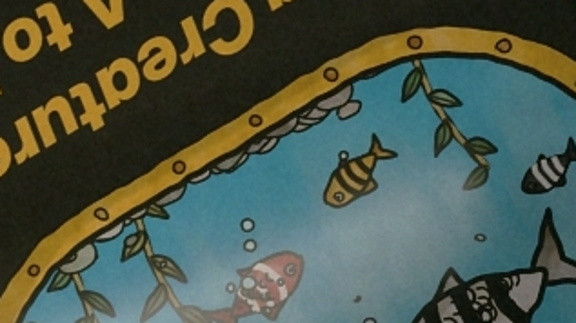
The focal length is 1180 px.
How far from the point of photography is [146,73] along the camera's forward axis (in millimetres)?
202

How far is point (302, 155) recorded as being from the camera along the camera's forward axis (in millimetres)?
198

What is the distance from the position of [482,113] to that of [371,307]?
1.46 inches

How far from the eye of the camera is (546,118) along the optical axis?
194 mm

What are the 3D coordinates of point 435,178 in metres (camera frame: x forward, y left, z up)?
(0.195, -0.024, -0.003)

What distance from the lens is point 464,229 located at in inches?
7.63

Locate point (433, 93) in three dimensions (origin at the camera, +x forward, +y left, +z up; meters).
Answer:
(0.196, -0.024, 0.011)

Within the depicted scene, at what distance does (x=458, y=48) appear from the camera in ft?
0.64

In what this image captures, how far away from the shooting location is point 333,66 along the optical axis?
19.8cm

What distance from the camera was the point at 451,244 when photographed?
0.19 m

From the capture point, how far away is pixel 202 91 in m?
0.20

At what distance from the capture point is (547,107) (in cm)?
19.4

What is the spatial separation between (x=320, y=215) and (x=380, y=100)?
0.02 meters

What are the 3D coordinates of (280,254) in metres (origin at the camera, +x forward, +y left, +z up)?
(0.197, 0.001, -0.016)

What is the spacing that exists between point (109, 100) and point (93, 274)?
0.095ft
